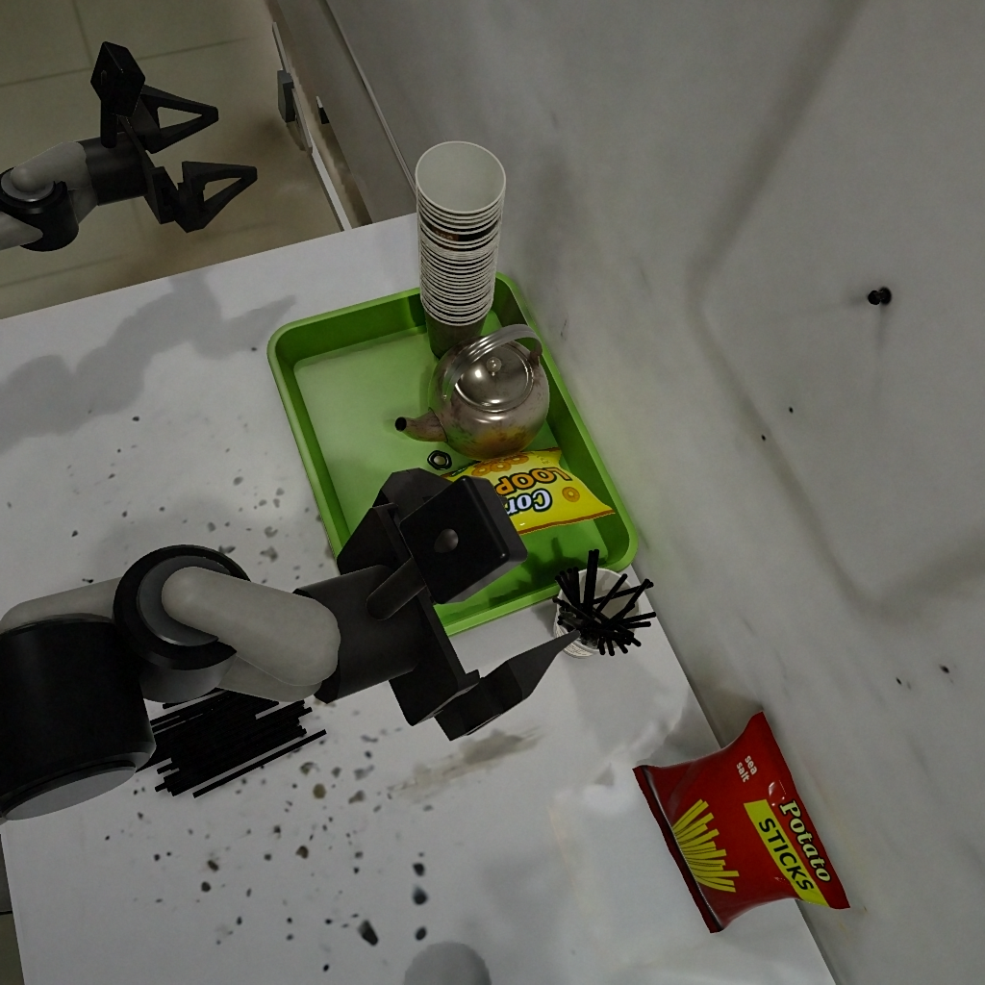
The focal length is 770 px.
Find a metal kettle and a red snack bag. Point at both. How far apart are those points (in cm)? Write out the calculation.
Metal kettle: at (447, 426), depth: about 74.1 cm
Red snack bag: at (733, 807), depth: about 60.2 cm
Offset in the image plane: about 38.6 cm
Depth offset = 74.1 - 60.2 = 13.9 cm
Straight-line distance = sqrt(offset in the image plane^2 + depth offset^2) = sqrt(38.6^2 + 13.9^2) = 41.0 cm
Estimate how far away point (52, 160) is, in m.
0.67
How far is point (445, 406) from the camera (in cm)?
73.1
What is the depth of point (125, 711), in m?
0.30
